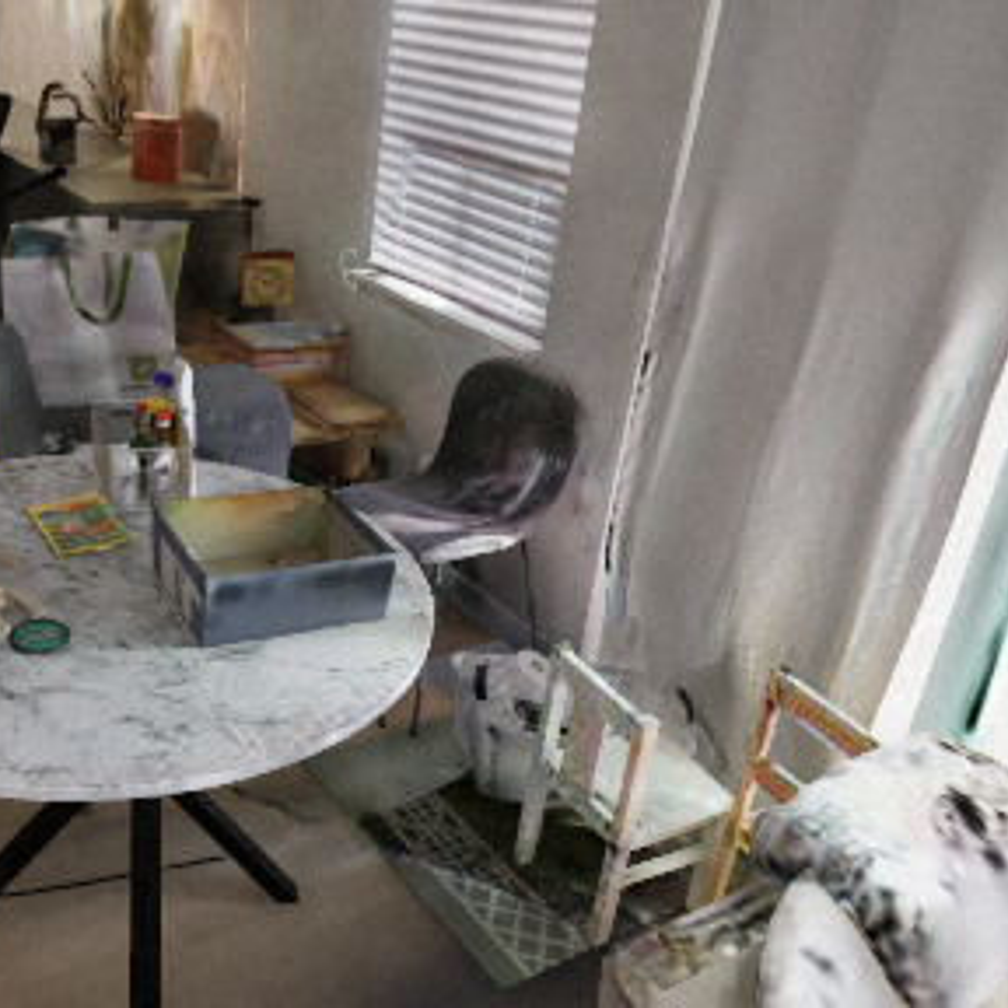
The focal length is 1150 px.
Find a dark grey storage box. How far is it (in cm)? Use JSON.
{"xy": [243, 544], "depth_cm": 193.4}
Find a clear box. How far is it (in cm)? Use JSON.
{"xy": [127, 481], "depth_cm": 203.0}
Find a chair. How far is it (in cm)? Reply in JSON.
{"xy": [495, 425], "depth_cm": 297.9}
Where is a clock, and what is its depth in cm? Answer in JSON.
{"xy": [260, 288], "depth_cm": 387.4}
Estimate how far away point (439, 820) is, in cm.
249.4
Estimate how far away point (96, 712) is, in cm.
150.7
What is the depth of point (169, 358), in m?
3.323
